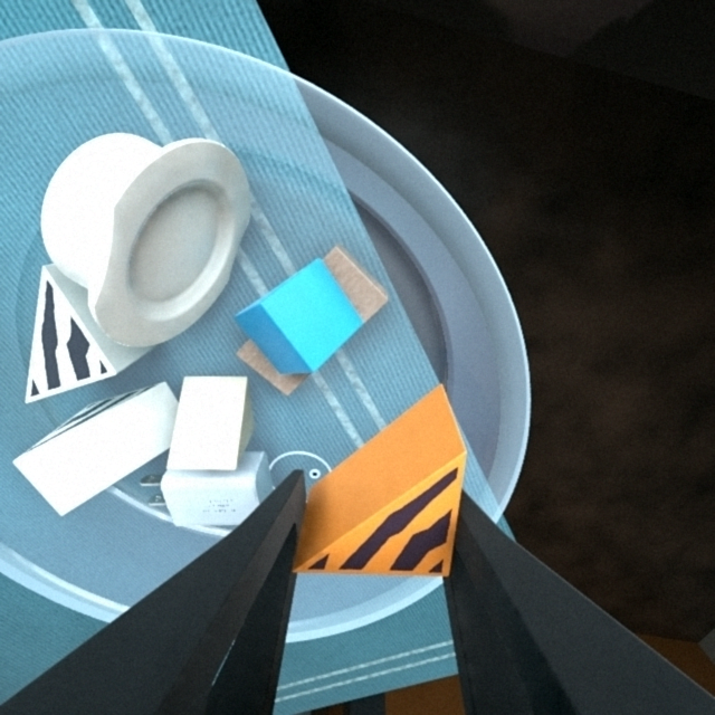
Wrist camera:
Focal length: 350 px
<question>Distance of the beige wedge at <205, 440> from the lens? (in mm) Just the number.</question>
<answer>148</answer>
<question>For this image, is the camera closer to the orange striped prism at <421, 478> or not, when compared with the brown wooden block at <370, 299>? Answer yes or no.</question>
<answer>Yes</answer>
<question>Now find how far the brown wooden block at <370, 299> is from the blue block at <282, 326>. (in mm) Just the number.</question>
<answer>35</answer>
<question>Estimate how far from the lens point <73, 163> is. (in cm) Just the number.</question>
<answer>8.5</answer>
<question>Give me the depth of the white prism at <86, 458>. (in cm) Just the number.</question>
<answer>14.3</answer>
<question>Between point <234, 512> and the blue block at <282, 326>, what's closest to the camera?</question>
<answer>blue block at <282, 326></answer>
